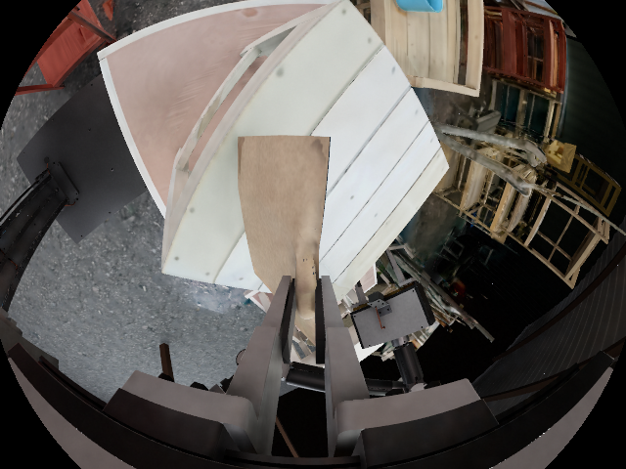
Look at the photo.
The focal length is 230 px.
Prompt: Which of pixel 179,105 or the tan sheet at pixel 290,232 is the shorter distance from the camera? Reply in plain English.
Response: Pretty sure it's the tan sheet at pixel 290,232.

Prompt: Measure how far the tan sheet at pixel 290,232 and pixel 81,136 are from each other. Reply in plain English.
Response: The distance is about 95.4 cm.

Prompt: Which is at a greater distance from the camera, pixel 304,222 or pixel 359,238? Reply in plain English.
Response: My answer is pixel 359,238.

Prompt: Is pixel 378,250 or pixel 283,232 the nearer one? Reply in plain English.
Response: Should be pixel 283,232.

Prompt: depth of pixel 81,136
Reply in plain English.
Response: About 45.2 cm from the camera.

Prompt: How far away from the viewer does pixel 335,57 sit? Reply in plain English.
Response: Its depth is about 15.1 cm.

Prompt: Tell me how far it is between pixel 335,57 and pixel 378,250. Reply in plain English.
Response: About 28.9 cm, straight-line.

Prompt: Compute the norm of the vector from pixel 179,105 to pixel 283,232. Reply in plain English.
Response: I get 48.3 cm.

